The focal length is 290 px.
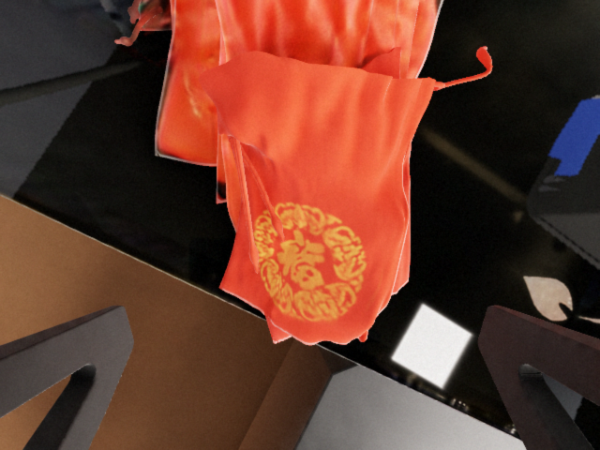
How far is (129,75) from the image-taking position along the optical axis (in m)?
0.16

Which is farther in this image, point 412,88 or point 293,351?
point 293,351

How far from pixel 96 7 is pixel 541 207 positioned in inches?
11.86

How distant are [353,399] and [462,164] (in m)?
0.34

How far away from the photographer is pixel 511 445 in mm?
426

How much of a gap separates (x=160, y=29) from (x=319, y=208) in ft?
0.44

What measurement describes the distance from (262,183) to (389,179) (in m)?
0.06

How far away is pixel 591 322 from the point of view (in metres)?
0.21

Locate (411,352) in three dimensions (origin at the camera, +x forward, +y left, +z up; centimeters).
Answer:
(19.0, -7.3, -8.3)

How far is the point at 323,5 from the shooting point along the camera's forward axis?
10.6 cm

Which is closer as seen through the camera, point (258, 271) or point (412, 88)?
point (412, 88)

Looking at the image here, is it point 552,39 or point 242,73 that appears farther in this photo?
point 552,39

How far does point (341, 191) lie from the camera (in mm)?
128

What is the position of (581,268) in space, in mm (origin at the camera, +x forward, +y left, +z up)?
(209, -203, -31)

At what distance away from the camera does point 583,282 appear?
0.688ft

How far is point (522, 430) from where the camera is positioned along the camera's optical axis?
0.07 m

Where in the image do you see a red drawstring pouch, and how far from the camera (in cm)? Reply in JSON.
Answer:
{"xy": [358, 220], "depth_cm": 13.3}

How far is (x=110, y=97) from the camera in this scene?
0.16 m
